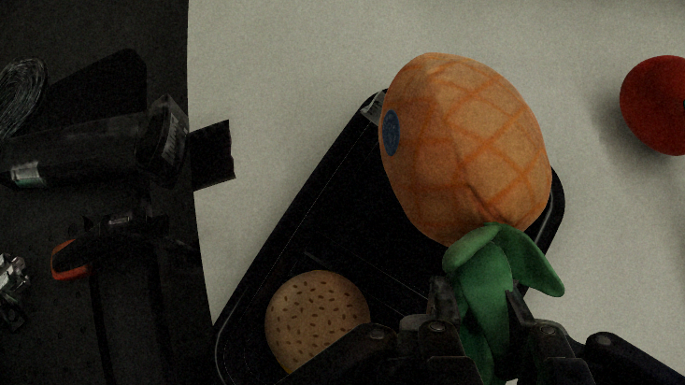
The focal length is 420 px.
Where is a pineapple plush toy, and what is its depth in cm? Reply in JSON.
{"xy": [452, 167], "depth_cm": 16.0}
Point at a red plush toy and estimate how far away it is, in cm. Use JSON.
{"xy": [655, 98], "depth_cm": 24.9}
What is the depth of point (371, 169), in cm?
28.8
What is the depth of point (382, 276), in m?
0.273
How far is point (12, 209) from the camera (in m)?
0.268
